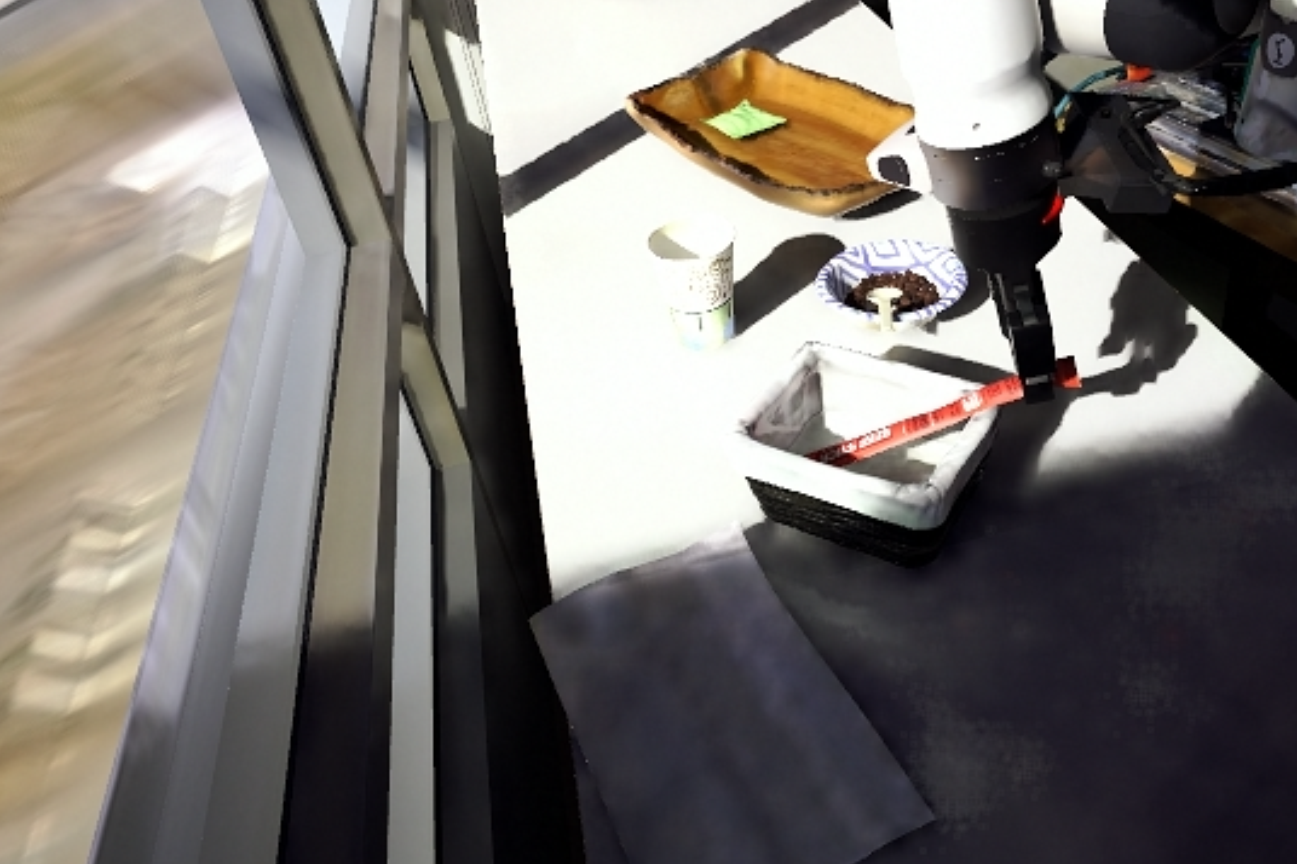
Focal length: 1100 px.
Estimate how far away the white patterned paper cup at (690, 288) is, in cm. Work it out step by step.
True size: about 13.5 cm
Endpoints: (690, 212), (690, 347)
Apparent size = 347 - 212 = 135 px
Depth = focal length * true size / apparent size = 1100 * 13.5 / 135 = 110.0 cm
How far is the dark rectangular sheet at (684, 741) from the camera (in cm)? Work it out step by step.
True size: about 17.6 cm
Endpoints: (598, 783), (830, 670)
Apparent size = sqrt((830 - 598)^2 + (783 - 670)^2) = 258 px
Depth = focal length * true size / apparent size = 1100 * 17.6 / 258 = 75.0 cm
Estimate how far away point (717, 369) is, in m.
1.090
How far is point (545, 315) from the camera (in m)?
1.211
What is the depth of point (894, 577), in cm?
84.6
